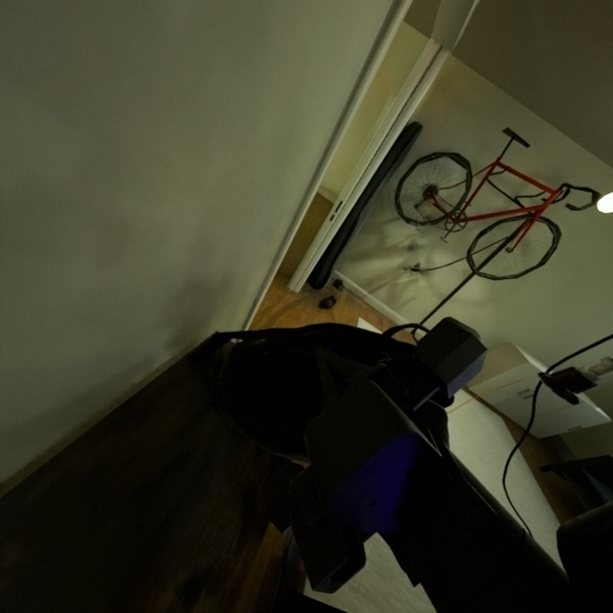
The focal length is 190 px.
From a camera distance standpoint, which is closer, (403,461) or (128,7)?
(403,461)

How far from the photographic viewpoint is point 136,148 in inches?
6.59

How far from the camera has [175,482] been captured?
1.066ft

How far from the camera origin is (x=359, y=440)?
7.5 cm

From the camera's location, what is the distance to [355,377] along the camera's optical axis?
151 millimetres

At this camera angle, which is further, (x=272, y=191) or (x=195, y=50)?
(x=272, y=191)

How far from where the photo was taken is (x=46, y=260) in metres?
0.162

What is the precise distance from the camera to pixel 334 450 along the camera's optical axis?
3.11 inches

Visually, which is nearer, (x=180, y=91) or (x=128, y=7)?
(x=128, y=7)

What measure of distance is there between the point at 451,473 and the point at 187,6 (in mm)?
348

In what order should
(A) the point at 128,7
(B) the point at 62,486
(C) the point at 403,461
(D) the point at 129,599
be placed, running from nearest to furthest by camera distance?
(C) the point at 403,461 < (A) the point at 128,7 < (D) the point at 129,599 < (B) the point at 62,486

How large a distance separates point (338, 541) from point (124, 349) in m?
0.395

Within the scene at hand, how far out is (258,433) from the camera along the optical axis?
1.132 feet

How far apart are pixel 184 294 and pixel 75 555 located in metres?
0.367

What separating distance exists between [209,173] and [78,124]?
0.417 ft

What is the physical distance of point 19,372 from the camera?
0.198 metres

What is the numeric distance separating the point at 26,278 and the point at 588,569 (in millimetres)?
351

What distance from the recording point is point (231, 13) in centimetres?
16.6

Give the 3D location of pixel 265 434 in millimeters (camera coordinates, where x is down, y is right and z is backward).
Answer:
(227, -73, -336)

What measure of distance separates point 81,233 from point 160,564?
1.443 ft

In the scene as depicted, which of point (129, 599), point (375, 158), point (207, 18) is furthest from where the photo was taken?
point (375, 158)

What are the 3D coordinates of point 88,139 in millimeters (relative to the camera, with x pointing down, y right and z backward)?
(-124, -161, -141)

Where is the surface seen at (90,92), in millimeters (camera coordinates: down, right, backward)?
(-145, -146, -128)
